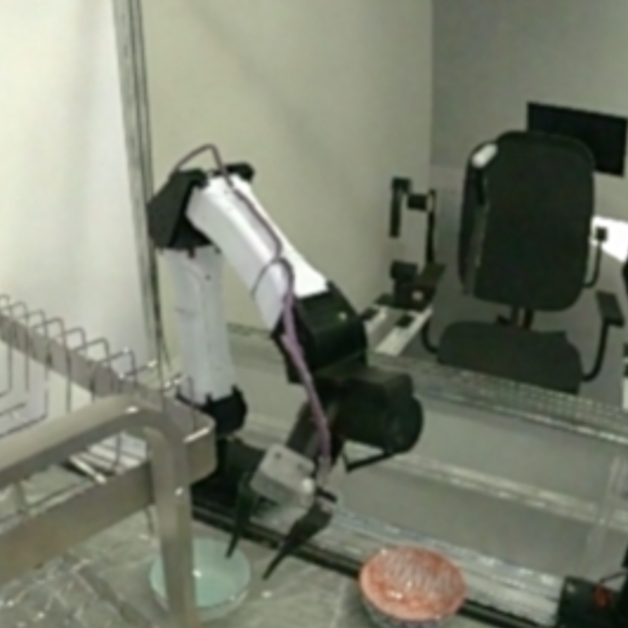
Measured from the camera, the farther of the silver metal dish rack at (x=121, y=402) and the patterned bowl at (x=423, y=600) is the patterned bowl.
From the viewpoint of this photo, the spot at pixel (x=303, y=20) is 1.79 metres away.
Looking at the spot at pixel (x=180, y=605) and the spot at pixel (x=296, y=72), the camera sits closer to the spot at pixel (x=180, y=605).
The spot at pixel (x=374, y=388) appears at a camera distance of 0.59 metres.
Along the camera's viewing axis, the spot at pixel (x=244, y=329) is 1.48 metres out.
